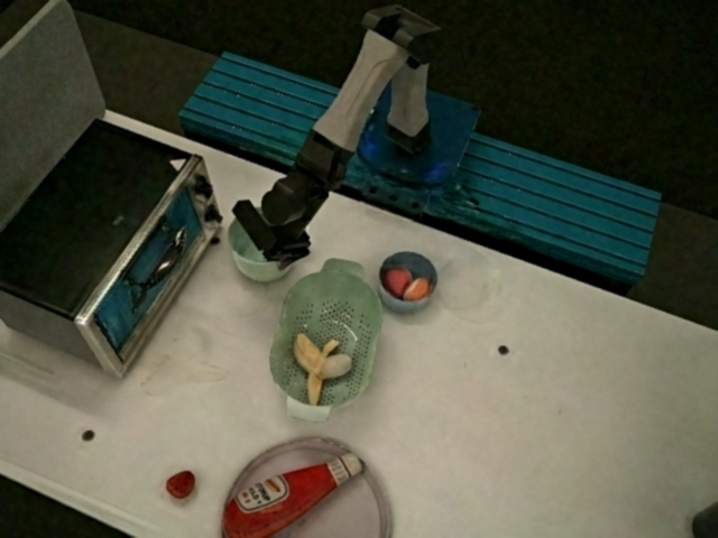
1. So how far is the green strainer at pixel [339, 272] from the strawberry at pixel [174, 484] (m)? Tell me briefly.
Close to 0.45 m.
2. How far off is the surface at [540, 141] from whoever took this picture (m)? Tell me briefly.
The surface at [540, 141] sits about 2.41 m away.
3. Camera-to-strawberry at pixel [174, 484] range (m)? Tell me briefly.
1.15 m, roughly.
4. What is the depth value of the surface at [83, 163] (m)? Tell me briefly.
The surface at [83, 163] sits about 1.28 m away.
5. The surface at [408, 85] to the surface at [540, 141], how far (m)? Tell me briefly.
The distance is about 1.27 m.
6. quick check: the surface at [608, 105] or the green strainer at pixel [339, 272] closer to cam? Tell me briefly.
The green strainer at pixel [339, 272] is nearer the lens.
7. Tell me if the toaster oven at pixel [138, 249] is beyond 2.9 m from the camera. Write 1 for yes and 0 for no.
0
